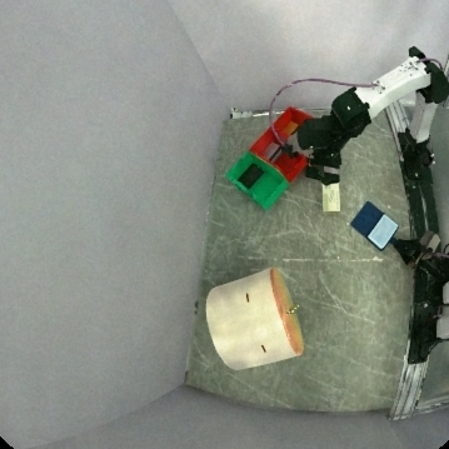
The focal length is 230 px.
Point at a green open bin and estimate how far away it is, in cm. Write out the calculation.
Location: (272, 178)
Edge pixels: (238, 161), (278, 196)
Span in the image = √((278 − 238)² + (196 − 161)²) = 53 px
True span ≈ 18.6 cm
Depth = focal length × true span ÷ span in the image = 230 × 18.6 ÷ 53 = 80.7 cm
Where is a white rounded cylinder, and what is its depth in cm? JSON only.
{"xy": [252, 302], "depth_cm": 42.9}
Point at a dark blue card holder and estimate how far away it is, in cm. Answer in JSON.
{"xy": [372, 225], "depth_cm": 61.8}
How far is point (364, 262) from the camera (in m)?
0.59
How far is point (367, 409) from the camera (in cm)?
37.9
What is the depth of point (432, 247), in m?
0.40
